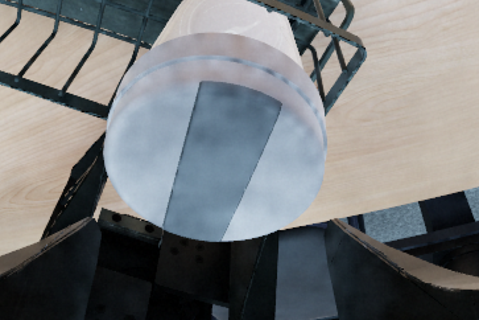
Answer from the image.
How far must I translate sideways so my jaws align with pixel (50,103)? Probably 0.144 m to the left.
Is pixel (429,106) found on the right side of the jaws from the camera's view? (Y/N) Y
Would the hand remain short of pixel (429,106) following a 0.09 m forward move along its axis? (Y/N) Y
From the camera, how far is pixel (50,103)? 0.334 m.
